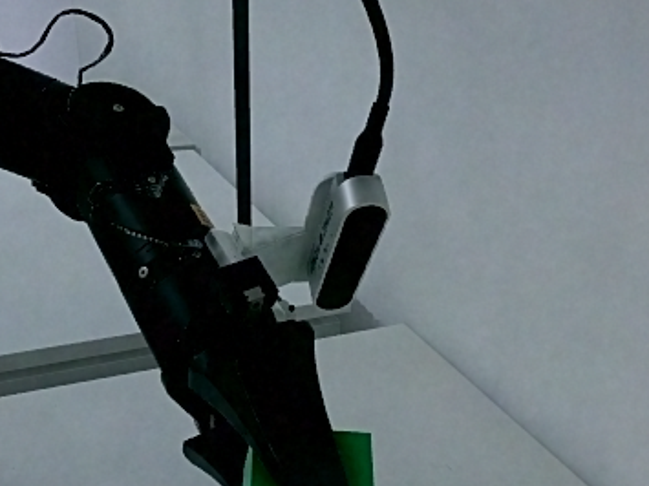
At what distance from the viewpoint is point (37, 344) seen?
0.834 m

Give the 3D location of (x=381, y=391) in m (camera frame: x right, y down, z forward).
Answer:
(0.065, 0.181, 0.770)

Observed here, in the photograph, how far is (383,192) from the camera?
296 millimetres

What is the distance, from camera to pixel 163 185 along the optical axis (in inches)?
12.79

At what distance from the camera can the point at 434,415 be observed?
73.0 centimetres

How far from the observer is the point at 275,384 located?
26.7 centimetres

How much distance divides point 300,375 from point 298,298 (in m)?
0.730

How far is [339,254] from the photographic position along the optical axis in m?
0.314

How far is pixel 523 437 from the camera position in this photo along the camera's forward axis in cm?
69.9

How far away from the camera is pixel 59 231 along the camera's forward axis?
122.3 cm

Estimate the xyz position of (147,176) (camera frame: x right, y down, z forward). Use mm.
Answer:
(-89, -31, 327)

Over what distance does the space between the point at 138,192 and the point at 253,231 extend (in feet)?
0.206

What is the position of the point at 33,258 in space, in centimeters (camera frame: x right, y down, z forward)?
(-49.9, 3.1, 109.8)

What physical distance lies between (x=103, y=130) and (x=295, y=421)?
182 millimetres

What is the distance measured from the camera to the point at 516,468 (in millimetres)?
651
